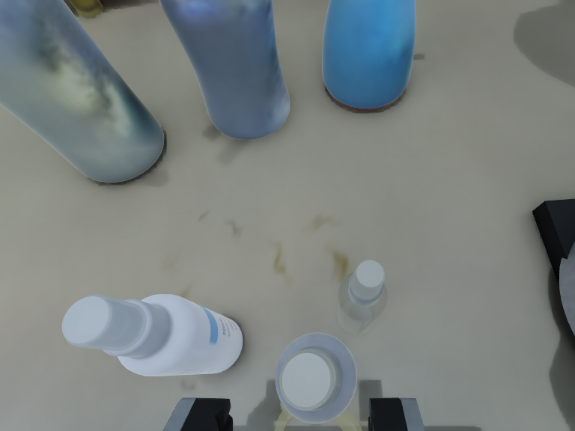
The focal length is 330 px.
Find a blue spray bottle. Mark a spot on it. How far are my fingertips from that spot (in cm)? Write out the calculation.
Where the fingertips would meet: at (300, 408), depth ~ 10.9 cm
Blue spray bottle: at (361, 80), depth ~ 28.5 cm
Forward = object depth - fingertip depth = 28.5 - 10.9 = 17.6 cm
Right of the fingertips ~ 3.4 cm
Down from the fingertips ~ -18.0 cm
Distance = sqrt(forward**2 + right**2 + down**2) = sqrt(17.6**2 + 3.4**2 + (-18.0)**2) = 25.4 cm
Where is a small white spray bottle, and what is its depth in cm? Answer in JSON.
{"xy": [197, 342], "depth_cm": 15.8}
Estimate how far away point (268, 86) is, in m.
0.270
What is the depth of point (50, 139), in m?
0.237
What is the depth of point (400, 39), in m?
0.262
